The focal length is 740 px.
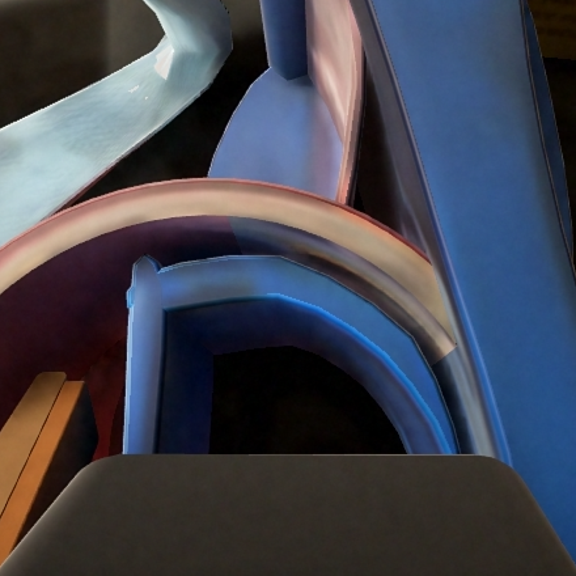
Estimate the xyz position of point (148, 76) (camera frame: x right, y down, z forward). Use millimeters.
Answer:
(-36, -55, 193)

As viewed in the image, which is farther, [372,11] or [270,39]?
[270,39]

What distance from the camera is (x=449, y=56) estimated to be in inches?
3.69

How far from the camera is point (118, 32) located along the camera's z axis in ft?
0.709

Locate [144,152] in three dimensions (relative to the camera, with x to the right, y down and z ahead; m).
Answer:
(-0.040, -0.038, 0.208)

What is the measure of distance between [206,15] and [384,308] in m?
0.093

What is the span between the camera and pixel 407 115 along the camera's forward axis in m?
0.092

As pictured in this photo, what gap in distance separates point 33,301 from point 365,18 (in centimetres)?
6.1

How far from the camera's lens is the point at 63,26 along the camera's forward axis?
21.7 centimetres

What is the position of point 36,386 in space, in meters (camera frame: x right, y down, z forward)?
(-0.036, 0.014, 0.109)

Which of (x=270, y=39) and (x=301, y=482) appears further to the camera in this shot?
(x=270, y=39)

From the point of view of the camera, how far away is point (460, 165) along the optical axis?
0.090m

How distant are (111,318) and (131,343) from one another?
33 mm

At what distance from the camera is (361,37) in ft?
0.343

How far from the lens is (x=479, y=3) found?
0.095 meters

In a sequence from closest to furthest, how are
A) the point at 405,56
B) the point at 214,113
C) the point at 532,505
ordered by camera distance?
1. the point at 532,505
2. the point at 405,56
3. the point at 214,113

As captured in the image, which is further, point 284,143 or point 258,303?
point 284,143

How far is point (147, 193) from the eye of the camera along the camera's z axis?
0.327 feet

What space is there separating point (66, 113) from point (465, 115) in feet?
0.433

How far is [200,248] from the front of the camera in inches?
4.49

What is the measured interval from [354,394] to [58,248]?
0.109 metres

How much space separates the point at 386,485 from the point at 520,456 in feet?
0.177

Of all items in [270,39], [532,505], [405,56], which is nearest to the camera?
[532,505]
